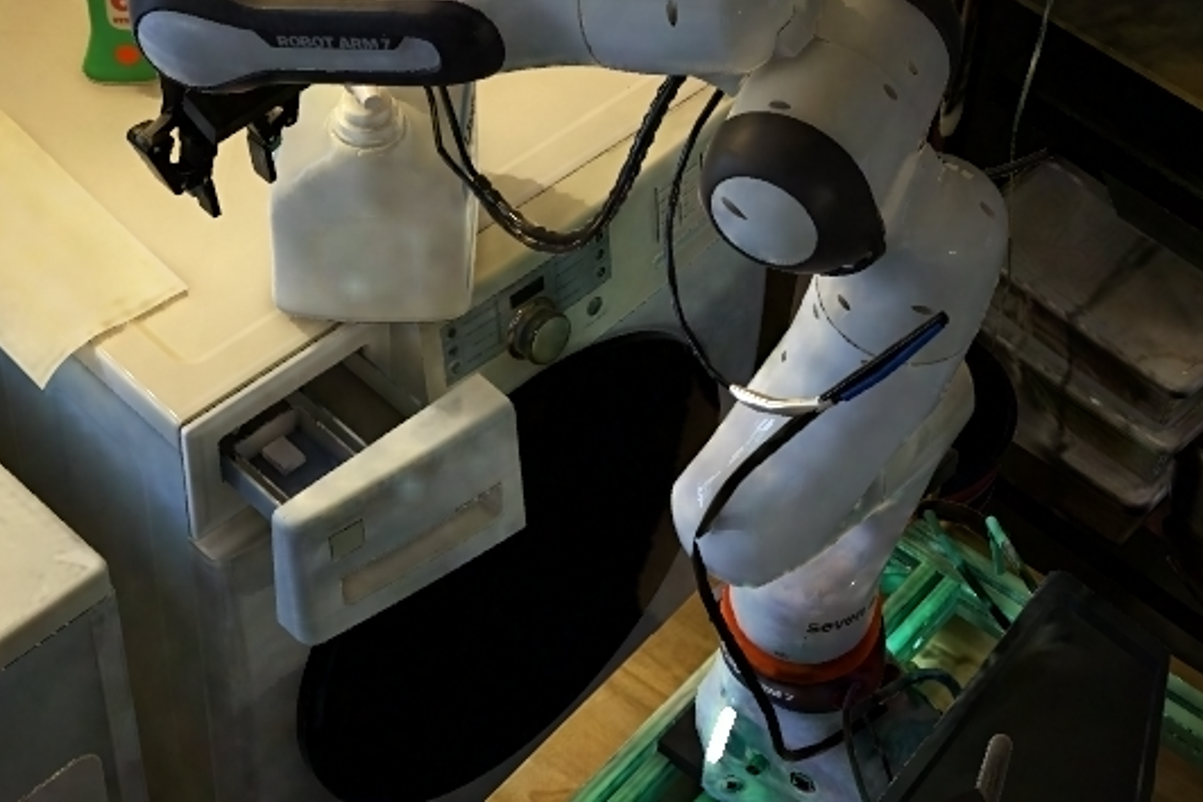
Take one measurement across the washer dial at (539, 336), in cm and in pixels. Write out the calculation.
Physical size ≈ 5.0 cm
Opposite edges: (523, 354), (563, 313)
Size in the image = sqrt((563 - 523)^2 + (354 - 313)^2) = 57 px
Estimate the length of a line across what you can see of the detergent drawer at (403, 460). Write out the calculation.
Physical size ≈ 22.7 cm
Opposite edges: (271, 536), (509, 400)
Size in the image = sqrt((509 - 271)^2 + (536 - 400)^2) = 274 px
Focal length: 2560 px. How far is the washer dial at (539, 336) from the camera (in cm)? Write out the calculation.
Depth = focal length * physical size / size in the image = 2560 * 5.0 / 57 = 224.6 cm
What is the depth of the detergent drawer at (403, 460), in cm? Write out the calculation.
Depth = focal length * physical size / size in the image = 2560 * 22.7 / 274 = 212.1 cm
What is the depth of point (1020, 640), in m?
1.937
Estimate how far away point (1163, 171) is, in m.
2.624
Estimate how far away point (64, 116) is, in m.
2.286
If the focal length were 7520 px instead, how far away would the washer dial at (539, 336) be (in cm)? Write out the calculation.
Depth = focal length * physical size / size in the image = 7520 * 5.0 / 57 = 659.6 cm
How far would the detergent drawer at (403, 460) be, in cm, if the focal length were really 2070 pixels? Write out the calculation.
Depth = focal length * physical size / size in the image = 2070 * 22.7 / 274 = 171.5 cm
